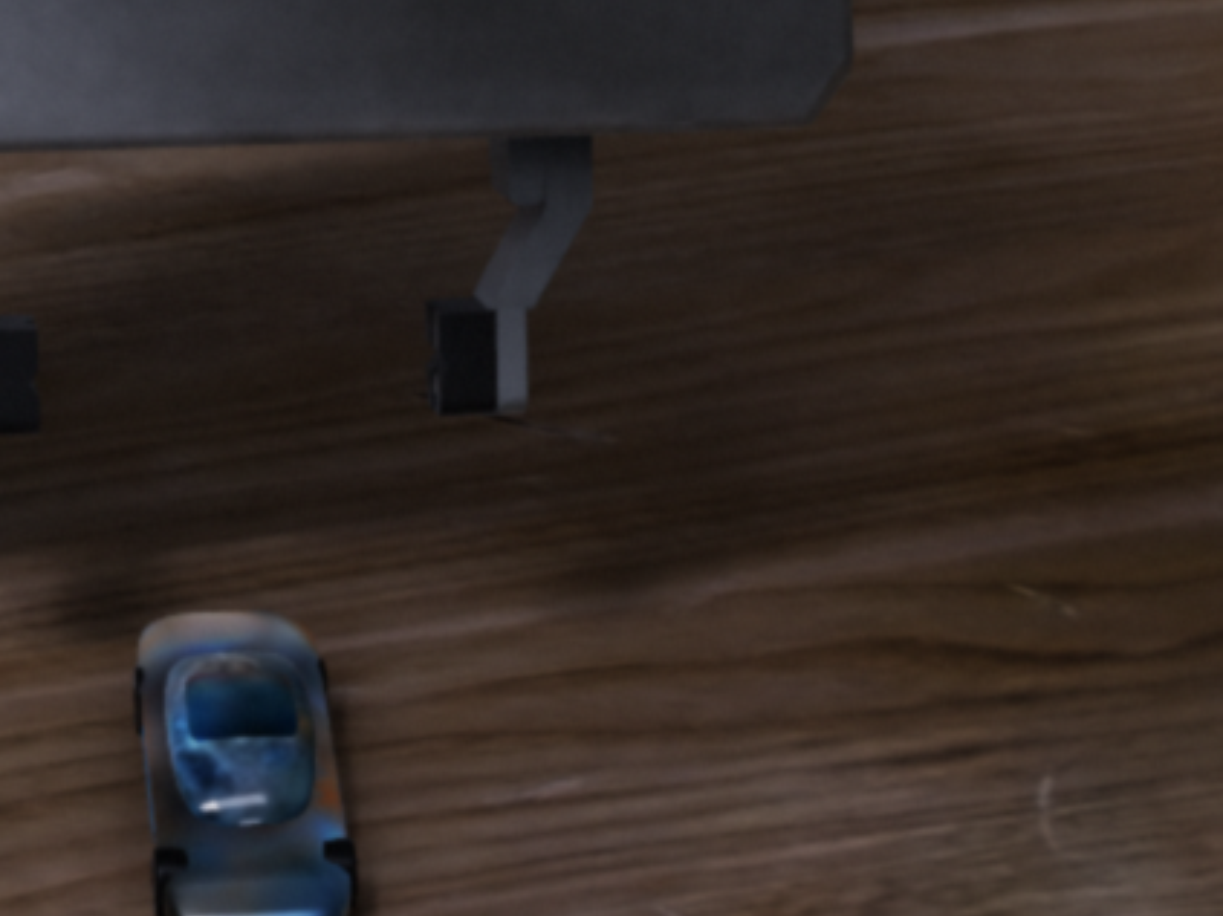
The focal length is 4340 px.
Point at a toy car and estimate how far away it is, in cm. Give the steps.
Pixel: (244, 874)
Opposite edges: (147, 792), (338, 772)
Size in pixels = √((338 - 147)² + (792 - 772)²) = 192 px
Actual size ≈ 3.0 cm
Distance from the camera = focal length × actual size / size in pixels = 4340 × 3.0 / 192 = 67.8 cm
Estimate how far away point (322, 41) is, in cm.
68.5
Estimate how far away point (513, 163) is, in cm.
70.1
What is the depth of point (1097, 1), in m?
0.954
